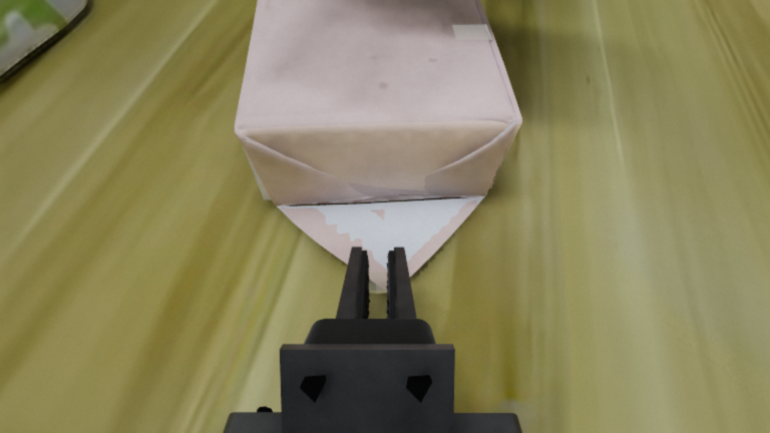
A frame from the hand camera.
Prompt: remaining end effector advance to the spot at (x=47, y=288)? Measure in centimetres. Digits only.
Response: 2.0

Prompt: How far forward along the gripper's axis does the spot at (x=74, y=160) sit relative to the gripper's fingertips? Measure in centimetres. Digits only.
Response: 9.3

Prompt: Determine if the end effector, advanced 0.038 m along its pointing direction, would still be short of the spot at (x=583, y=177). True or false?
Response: True.

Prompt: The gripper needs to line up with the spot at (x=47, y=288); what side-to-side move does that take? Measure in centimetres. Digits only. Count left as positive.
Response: +15.9

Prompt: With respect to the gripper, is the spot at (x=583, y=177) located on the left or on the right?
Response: right

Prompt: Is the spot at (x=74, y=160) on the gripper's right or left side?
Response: left

